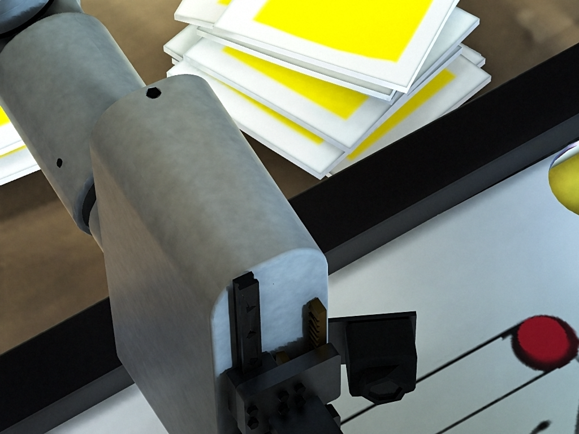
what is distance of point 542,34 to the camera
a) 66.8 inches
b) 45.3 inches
b

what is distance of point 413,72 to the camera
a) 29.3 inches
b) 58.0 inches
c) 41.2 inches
c

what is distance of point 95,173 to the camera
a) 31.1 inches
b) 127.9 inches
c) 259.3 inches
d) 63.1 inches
a

